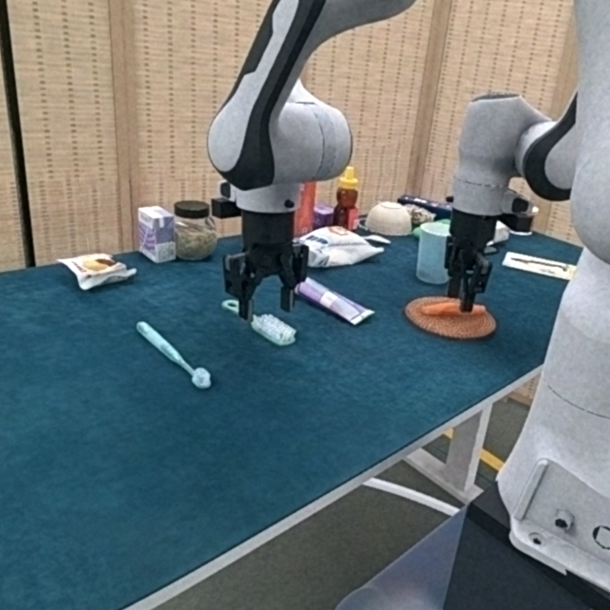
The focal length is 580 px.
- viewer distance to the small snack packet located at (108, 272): 99.9cm.
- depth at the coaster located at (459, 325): 95.3cm.
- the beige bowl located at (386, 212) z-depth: 138.9cm.
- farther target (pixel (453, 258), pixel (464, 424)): Pixel (464, 424).
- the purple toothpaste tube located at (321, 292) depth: 98.7cm.
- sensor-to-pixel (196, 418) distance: 70.0cm.
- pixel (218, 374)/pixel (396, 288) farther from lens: Pixel (396, 288).
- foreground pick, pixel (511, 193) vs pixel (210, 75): Pixel (511, 193).
